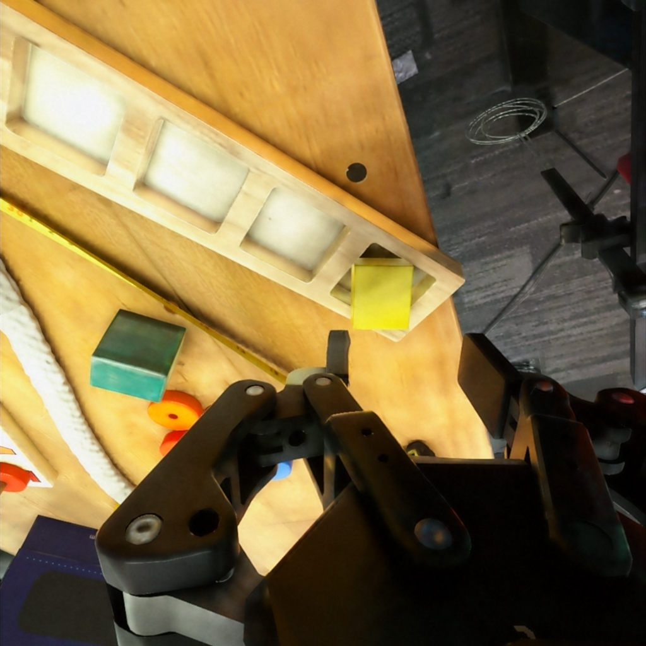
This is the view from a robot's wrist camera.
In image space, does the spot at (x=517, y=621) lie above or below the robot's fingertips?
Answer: below
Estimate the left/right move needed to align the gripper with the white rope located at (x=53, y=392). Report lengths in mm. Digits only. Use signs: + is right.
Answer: -211
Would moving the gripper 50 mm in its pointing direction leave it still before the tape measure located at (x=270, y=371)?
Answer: yes
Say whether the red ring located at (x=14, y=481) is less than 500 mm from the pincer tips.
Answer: yes
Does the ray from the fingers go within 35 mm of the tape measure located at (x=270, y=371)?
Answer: no
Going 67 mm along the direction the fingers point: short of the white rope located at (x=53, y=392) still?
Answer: yes
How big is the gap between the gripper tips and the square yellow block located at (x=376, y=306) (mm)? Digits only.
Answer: 46
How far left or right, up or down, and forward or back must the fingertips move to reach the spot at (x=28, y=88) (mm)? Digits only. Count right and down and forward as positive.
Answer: (-148, -93, +43)
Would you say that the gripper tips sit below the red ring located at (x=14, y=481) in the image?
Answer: no
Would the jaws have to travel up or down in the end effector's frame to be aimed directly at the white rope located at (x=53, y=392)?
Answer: down
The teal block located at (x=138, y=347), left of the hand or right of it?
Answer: left
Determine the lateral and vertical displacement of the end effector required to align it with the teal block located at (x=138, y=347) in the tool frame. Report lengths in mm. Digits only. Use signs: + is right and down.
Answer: (-134, +32)
